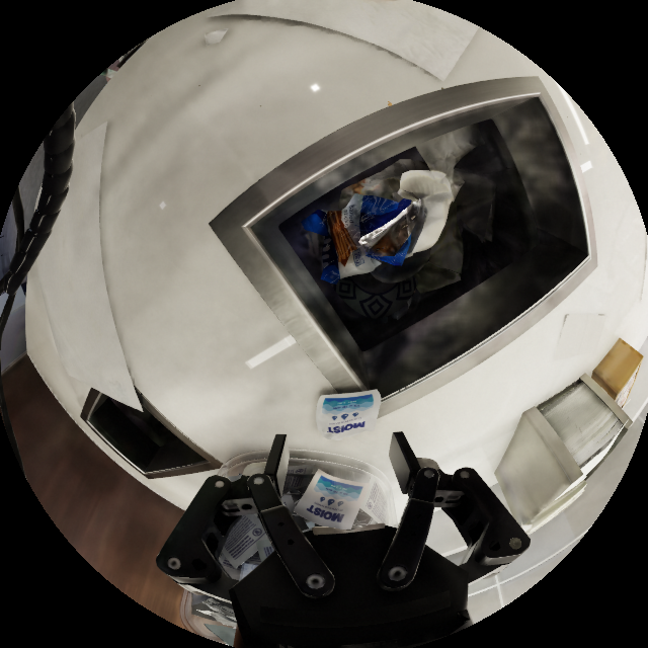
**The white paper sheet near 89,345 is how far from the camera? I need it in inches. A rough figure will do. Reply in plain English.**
Somewhere near 6in.

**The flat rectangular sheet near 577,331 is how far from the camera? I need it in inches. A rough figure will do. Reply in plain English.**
Somewhere near 5in.

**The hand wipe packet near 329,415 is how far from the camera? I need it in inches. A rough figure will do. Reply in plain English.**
Somewhere near 7in.

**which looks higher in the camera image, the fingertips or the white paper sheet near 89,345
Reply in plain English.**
The white paper sheet near 89,345 is higher in the camera image.

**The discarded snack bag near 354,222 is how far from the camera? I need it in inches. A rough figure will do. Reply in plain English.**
Somewhere near 10in.

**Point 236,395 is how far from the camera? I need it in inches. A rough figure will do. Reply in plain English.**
Somewhere near 7in.

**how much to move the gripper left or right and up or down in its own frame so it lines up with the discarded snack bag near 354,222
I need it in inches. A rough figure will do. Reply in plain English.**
The gripper should go 1in to the right and 7in up.

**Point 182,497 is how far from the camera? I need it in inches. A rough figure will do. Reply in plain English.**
Somewhere near 13in.

